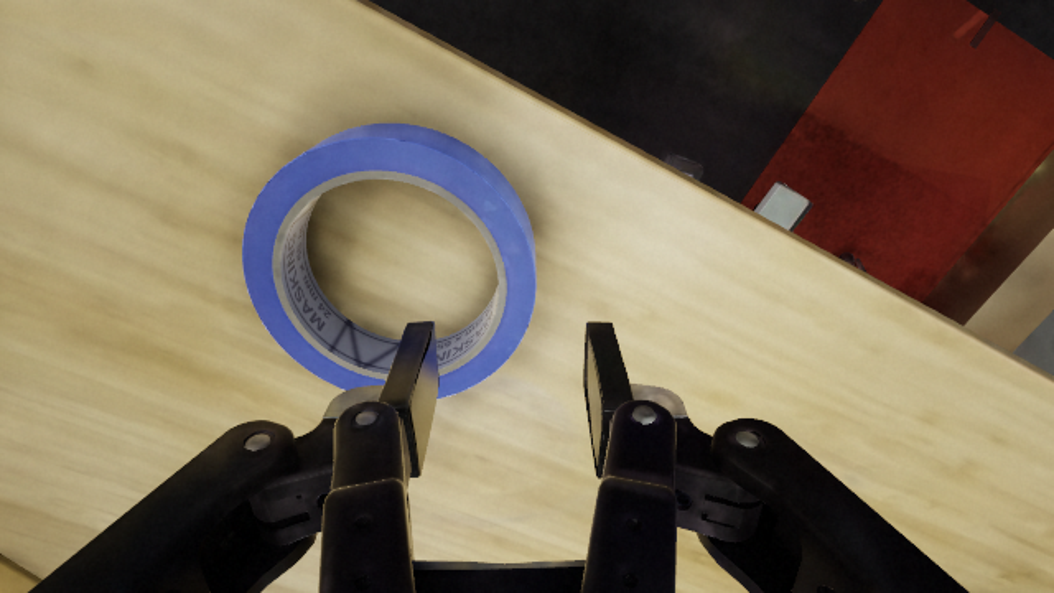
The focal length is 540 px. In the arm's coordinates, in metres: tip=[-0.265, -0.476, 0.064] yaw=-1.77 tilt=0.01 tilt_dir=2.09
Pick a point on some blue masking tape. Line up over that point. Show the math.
Blue masking tape: at (305, 333)
Where the gripper would land: (515, 282)
Offset right in the image ≈ -0.077 m
Offset up in the image ≈ -0.022 m
Image right, in the arm's axes = (cos(yaw), sin(yaw)) = (cos(-1.77), sin(-1.77)) = (-0.198, -0.980)
Image up, in the arm's axes = (-sin(yaw), cos(yaw)) = (0.980, -0.198)
Move = offset right × image right + offset up × image up = -0.077 × (-0.198, -0.980) + (-0.022) × (0.980, -0.198) = (-0.006, 0.080) m
New position = tip + move = (-0.265, -0.476) + (-0.006, 0.080) = (-0.271, -0.396) m
Length of the move = √((-0.006)² + 0.080²) = 0.080 m
Lined up before the move (within 0.02 m)? 0.080 ≥ 0.02, so no
